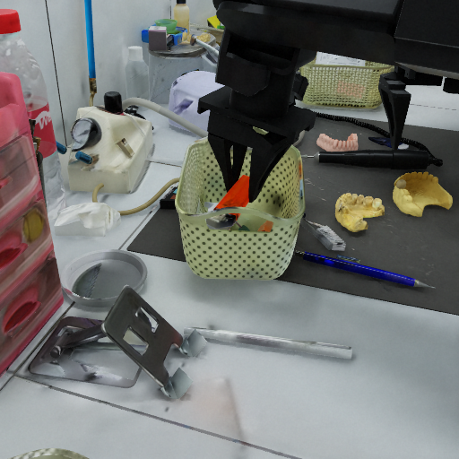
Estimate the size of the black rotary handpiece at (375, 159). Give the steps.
Actual size ≈ 17.0 cm
Endpoints: (315, 159), (438, 159)
Size in the image = 438 - 315 = 123 px
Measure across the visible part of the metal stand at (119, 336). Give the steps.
Actual size ≈ 13.1 cm
Endpoints: (56, 325), (200, 350)
Size in the image = √((200 - 56)² + (350 - 325)²) = 146 px
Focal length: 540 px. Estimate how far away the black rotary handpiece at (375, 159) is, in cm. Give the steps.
Depth = focal length · actual size / size in the image = 540 · 17.0 / 123 = 74.6 cm
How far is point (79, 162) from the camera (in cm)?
67.3
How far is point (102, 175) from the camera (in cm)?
67.3
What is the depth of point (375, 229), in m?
0.629
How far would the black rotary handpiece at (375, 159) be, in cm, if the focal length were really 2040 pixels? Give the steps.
Depth = focal length · actual size / size in the image = 2040 · 17.0 / 123 = 282.0 cm
